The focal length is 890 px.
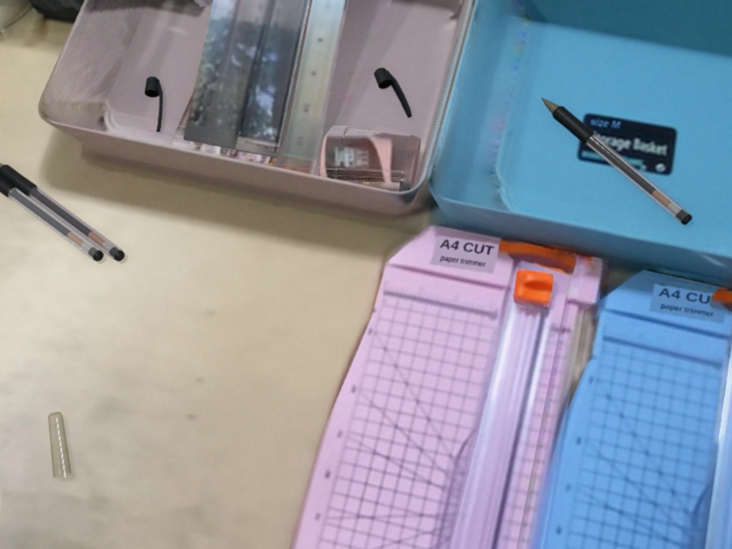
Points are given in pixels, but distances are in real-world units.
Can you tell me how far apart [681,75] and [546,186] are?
0.485ft

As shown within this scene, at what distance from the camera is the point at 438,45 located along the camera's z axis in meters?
0.739

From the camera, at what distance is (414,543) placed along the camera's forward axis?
0.594m

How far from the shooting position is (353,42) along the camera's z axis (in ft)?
2.448

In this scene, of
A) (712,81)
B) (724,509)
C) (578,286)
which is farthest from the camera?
(712,81)

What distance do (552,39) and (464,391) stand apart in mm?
308

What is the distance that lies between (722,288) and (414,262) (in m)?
0.223

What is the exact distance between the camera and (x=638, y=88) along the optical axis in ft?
2.334

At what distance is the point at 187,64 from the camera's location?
29.54 inches

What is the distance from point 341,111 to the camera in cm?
72.4

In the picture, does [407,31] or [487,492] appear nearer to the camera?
[487,492]

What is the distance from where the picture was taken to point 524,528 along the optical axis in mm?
589

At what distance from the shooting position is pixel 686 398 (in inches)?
24.33

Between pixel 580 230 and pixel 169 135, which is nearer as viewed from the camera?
pixel 580 230

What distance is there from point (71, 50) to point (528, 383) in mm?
433

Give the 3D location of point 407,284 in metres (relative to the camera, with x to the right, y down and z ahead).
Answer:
(0.031, 0.007, 0.660)

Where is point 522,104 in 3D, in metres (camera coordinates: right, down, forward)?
(0.125, -0.137, 0.714)
